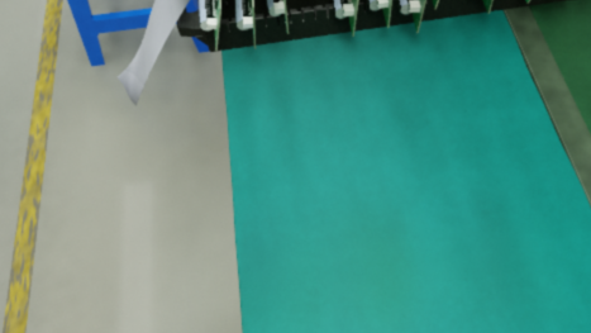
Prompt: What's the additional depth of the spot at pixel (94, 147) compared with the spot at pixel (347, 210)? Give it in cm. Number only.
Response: 91.4

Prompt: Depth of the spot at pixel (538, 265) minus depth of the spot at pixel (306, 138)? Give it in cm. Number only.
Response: -7.9

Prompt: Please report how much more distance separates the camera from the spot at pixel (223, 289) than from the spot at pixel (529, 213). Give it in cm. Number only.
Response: 72.1

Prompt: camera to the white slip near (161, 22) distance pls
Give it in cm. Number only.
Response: 59.3

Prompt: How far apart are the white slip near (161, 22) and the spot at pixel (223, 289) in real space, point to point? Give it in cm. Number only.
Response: 74.8

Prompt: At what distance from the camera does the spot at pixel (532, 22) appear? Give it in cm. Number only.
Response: 61.6

